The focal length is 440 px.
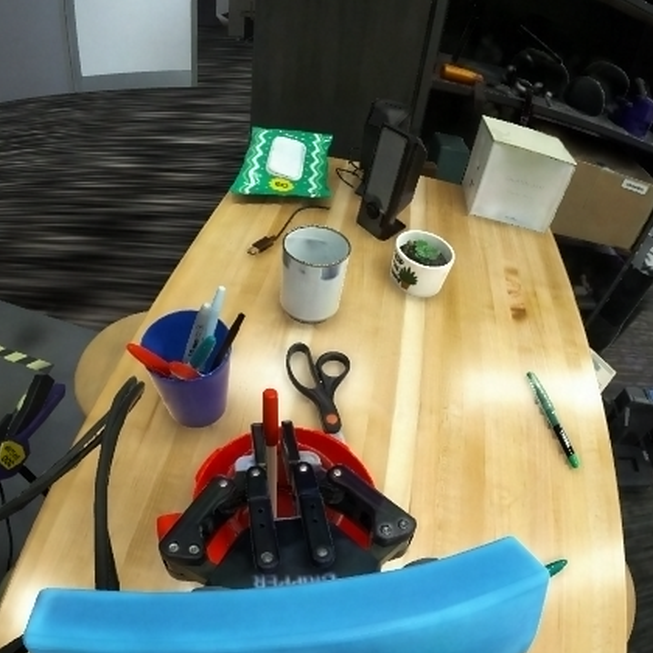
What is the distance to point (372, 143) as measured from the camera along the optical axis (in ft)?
2.179

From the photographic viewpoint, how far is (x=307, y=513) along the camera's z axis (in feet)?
0.674

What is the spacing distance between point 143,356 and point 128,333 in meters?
0.623

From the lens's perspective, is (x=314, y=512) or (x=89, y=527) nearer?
(x=314, y=512)

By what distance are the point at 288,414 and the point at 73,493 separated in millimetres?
230

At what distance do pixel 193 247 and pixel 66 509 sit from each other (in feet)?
1.285

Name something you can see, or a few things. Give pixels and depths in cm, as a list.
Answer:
- speaker [400, 179]: 59.0 cm
- white box [496, 168]: 67.9 cm

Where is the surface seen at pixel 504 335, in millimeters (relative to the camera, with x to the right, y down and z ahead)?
(237, 11, 558)

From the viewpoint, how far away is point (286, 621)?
0.284 ft

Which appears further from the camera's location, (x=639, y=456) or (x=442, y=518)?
(x=639, y=456)

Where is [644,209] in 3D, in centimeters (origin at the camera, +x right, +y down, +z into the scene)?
(103.8, -37.9, 115.2)

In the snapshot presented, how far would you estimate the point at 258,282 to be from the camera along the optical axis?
0.570 metres

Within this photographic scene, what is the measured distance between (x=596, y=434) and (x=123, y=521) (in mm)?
528

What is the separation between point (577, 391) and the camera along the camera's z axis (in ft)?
1.661

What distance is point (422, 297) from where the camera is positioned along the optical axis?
1.923ft

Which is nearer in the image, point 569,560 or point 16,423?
point 569,560

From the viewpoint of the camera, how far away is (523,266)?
66.9 centimetres

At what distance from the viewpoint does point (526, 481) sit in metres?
0.416
